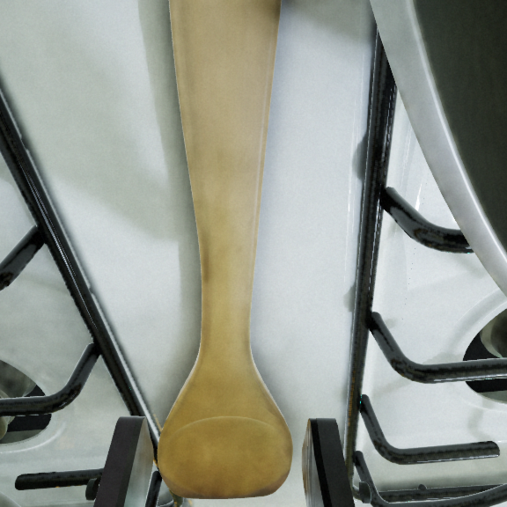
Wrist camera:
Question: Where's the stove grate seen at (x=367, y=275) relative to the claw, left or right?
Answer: right

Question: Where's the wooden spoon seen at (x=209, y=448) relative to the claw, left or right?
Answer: left

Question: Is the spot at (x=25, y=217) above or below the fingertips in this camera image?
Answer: above

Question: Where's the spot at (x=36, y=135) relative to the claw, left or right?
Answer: left

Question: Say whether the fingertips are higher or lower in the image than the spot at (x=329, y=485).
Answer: higher

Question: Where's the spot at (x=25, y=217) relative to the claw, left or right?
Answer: left

